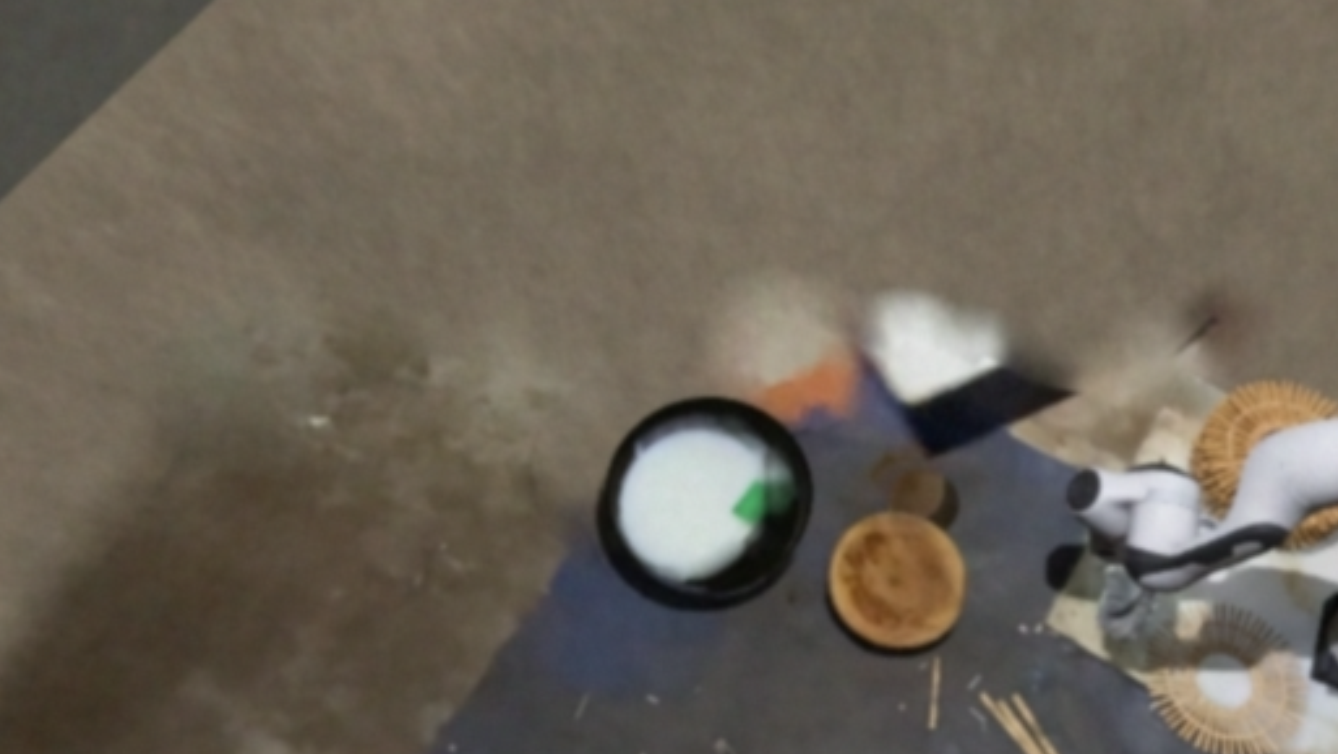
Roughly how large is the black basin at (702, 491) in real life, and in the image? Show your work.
Physical size: about 35.7 cm
Opposite edges: (637, 565), (780, 422)
Size in pixels = sqrt((780 - 637)^2 + (565 - 422)^2) = 202 px
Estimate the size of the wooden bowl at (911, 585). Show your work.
Physical size: about 23.4 cm
Opposite edges: (827, 579), (967, 579)
Size in pixels = 967 - 827 = 140 px
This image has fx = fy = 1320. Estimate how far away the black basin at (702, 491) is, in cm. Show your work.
Depth = focal length * physical size / size in pixels = 1320 * 35.7 / 202 = 233.3 cm
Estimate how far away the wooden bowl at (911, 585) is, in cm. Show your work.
Depth = focal length * physical size / size in pixels = 1320 * 23.4 / 140 = 220.6 cm
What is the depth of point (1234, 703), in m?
2.148
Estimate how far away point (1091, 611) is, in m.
2.242
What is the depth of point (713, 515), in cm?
234.9
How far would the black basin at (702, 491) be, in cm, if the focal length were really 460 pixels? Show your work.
Depth = focal length * physical size / size in pixels = 460 * 35.7 / 202 = 81.3 cm
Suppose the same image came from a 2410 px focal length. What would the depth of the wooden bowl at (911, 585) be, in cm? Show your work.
Depth = focal length * physical size / size in pixels = 2410 * 23.4 / 140 = 402.8 cm
